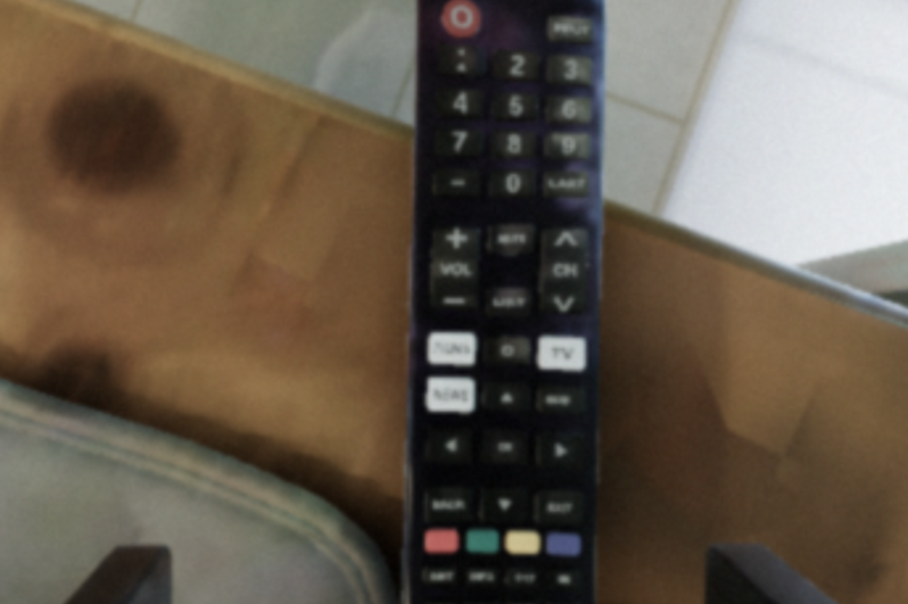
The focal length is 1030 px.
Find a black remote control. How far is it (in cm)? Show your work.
Location: (465, 431)
Edge pixels: (406, 351), (598, 354)
Size in the image = √((598 - 406)² + (354 - 351)²) = 192 px
Actual size ≈ 4.3 cm
Distance from the camera = focal length · actual size / size in the image = 1030 · 4.3 / 192 = 23.1 cm
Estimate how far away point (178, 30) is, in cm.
114.7
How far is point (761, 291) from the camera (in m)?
0.258
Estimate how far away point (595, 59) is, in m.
0.233
